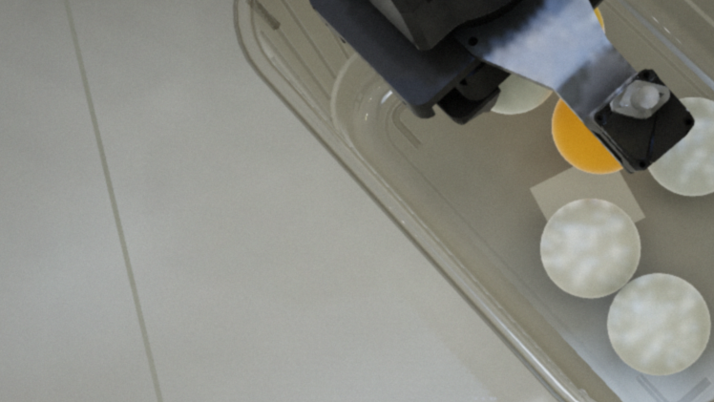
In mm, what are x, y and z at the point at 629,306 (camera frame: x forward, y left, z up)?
(694, -107, -41)

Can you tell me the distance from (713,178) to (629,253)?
0.05m

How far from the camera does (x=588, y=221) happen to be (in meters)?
0.71

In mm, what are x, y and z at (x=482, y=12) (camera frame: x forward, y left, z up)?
(598, -42, 63)

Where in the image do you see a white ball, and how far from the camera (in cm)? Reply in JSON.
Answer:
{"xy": [577, 234], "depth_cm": 70.6}

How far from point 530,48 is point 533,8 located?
0.050 ft

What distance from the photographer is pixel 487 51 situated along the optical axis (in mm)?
616

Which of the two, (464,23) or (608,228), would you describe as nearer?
(464,23)

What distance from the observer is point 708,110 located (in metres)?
0.72

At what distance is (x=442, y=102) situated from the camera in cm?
64.9

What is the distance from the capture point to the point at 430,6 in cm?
58.0

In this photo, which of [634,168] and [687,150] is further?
[687,150]

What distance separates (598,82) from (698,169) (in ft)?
0.40

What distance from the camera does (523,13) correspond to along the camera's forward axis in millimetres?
617

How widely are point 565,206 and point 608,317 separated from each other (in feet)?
0.16

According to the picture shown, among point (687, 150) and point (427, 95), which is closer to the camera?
point (427, 95)

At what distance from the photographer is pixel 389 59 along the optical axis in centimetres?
62.7

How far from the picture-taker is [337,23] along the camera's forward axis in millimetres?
637
